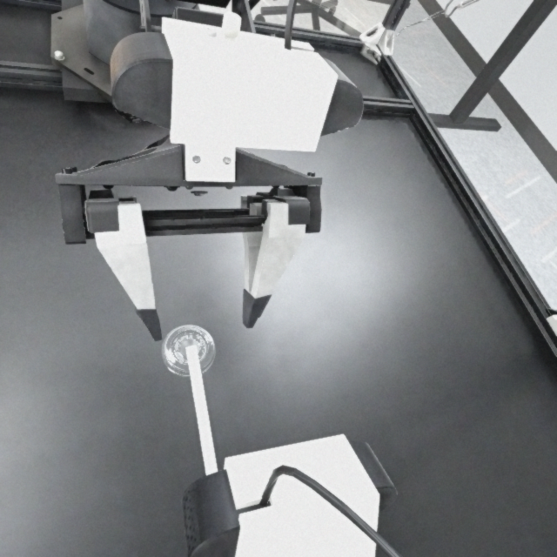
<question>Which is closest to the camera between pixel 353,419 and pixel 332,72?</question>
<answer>pixel 332,72</answer>
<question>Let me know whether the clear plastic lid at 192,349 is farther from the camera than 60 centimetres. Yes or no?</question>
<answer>no</answer>
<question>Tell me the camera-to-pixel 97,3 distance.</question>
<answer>roughly 40.8 centimetres</answer>
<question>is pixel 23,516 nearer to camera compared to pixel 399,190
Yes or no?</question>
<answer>yes</answer>
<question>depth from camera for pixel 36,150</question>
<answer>roughly 41.3 centimetres</answer>
